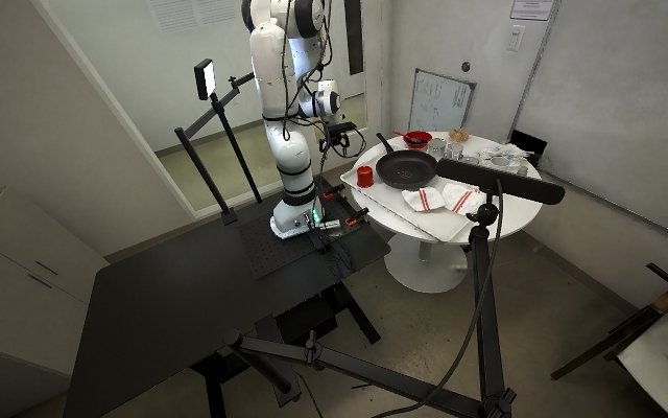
range to the red bowl at x=427, y=136 (m): 1.5
pixel x=220, y=202 depth (from camera) (m): 1.1
greater camera distance (the black pan at x=415, y=166, pixel x=418, y=86): pixel x=418, y=86
farther one between pixel x=385, y=39 and pixel x=645, y=223: pixel x=385, y=39
pixel x=47, y=280 depth from viewpoint (m): 1.5
closer one (pixel x=253, y=187, pixel x=48, y=282): pixel x=253, y=187
the black pan at x=415, y=166 → the red bowl at x=427, y=136 length (m): 0.3
